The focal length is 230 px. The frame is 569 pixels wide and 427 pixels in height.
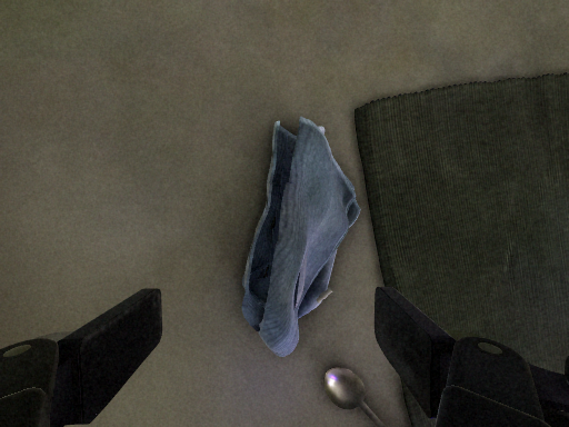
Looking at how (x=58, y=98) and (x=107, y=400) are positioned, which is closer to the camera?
(x=107, y=400)

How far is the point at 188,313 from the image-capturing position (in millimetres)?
194

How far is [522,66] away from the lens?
0.797 ft

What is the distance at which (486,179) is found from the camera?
0.767 feet

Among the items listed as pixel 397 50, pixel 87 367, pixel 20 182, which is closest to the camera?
pixel 87 367

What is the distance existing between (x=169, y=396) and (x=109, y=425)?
0.048m

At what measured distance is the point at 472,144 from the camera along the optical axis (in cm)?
23.0

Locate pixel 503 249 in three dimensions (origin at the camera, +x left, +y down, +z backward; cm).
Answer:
(-22.5, 3.7, -24.0)

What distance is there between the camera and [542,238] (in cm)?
24.8

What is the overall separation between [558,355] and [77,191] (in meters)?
0.493

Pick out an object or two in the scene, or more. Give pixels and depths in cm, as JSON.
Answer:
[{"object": "blue towel", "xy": [311, 180], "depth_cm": 16.8}, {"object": "silver utensil", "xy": [345, 381], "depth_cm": 21.6}]

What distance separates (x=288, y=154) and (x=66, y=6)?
0.197 meters

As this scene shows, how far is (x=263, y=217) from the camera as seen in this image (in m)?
0.177

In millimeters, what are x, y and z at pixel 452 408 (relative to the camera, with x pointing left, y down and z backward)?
(-22, 26, -31)

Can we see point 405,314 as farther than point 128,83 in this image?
No

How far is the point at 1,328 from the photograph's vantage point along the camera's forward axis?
0.172 m

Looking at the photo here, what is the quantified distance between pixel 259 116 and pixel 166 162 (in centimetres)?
8.6

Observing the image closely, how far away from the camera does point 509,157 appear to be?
237 mm
